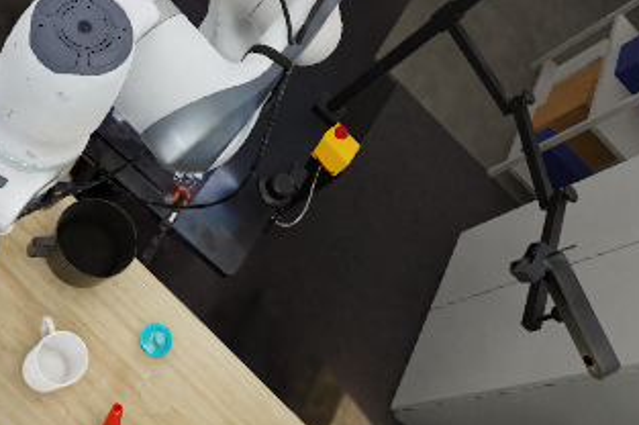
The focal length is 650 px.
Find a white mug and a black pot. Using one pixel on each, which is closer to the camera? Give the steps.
White mug: pixel (60, 348), depth: about 94.6 cm
Black pot: pixel (88, 238), depth: about 105.2 cm
Compare the depths: 94.6 < 105.2
Answer: white mug
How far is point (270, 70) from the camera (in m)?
0.542
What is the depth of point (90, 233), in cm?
105.7
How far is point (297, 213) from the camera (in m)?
2.400
